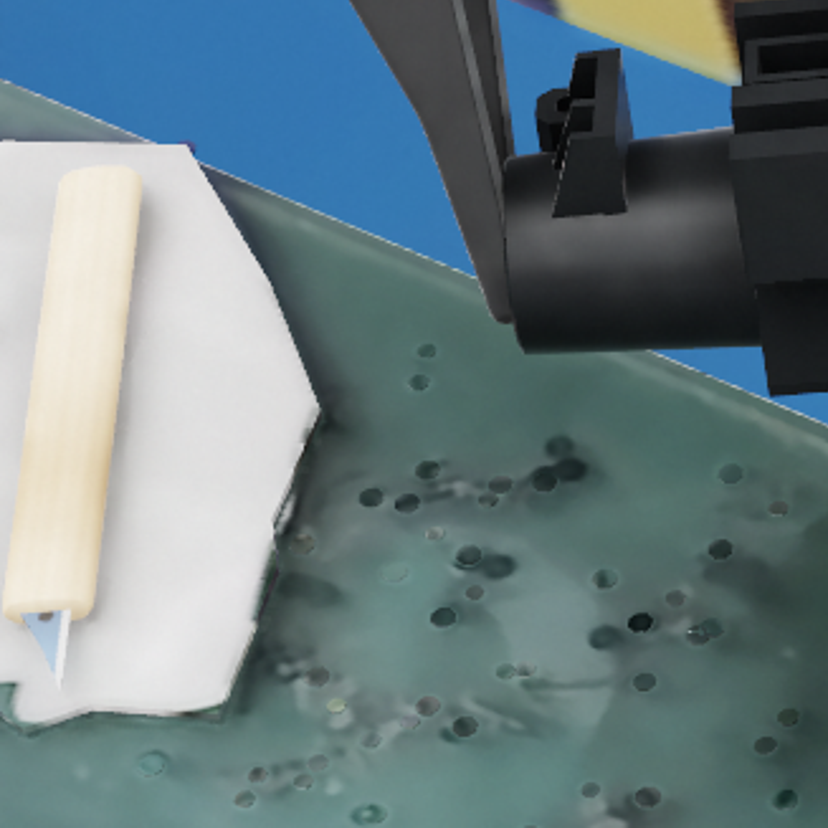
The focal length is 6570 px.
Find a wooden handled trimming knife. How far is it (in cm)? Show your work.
Location: (87, 294)
Edges: (25, 419), (113, 430)
Size in pixels = sqrt((113 - 25)^2 + (430 - 419)^2) = 89 px
Physical size ≈ 1.5 cm
Depth = focal length * physical size / size in pixels = 6570 * 1.5 / 89 = 110.7 cm
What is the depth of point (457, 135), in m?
0.885
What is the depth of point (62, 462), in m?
1.104
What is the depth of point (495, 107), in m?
0.910
